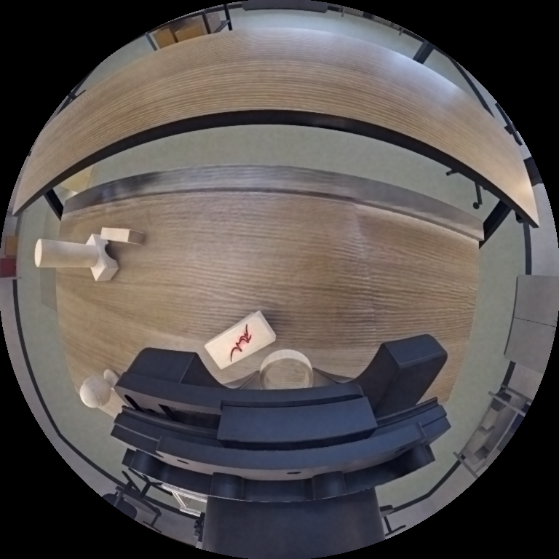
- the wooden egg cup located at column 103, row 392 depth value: 7 inches.
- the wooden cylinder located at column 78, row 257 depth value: 5 inches.
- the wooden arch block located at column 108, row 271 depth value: 7 inches.
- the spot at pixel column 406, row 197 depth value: 7 inches.
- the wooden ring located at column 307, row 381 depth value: 5 inches.
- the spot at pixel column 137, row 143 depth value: 3 inches.
